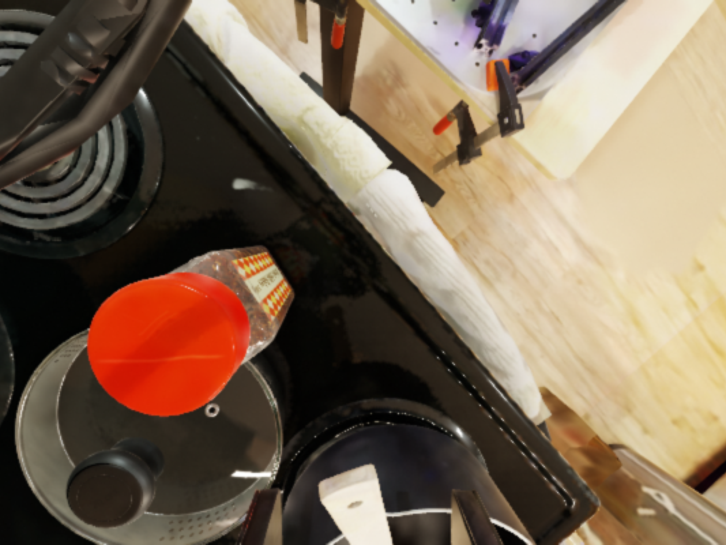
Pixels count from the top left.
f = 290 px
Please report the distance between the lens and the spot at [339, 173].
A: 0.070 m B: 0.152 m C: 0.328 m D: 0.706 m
C
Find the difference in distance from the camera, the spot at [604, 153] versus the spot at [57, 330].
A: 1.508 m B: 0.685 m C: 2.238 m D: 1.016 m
D
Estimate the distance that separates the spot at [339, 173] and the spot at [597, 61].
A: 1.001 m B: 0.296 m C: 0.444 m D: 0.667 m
C
